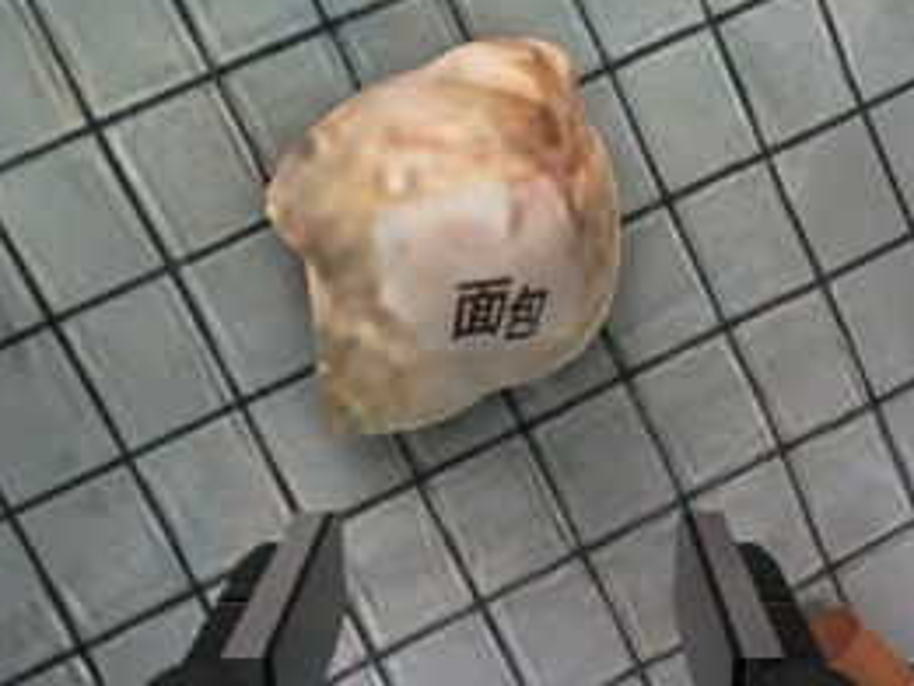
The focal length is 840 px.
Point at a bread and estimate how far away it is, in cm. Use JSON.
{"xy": [411, 316], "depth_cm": 24.1}
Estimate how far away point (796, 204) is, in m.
0.287
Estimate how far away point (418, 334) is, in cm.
24.3
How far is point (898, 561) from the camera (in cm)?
29.9
